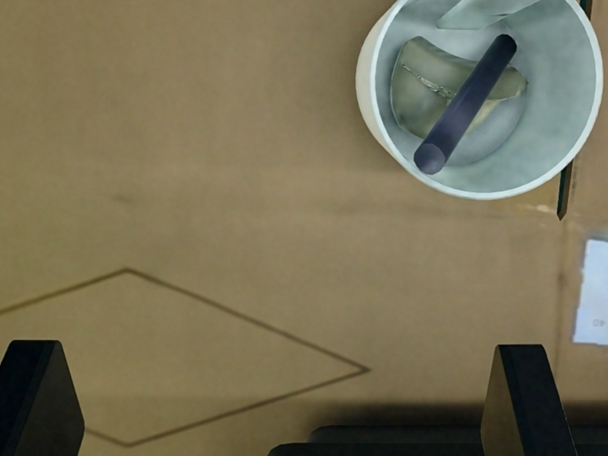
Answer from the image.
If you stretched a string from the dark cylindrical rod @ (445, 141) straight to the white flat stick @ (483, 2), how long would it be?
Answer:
around 53 mm
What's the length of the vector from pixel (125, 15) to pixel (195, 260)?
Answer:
around 116 mm
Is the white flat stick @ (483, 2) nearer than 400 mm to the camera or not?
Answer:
yes
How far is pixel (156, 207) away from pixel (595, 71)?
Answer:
around 202 mm
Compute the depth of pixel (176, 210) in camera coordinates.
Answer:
around 365 mm
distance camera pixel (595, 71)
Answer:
around 266 mm
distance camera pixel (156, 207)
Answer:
around 365 mm
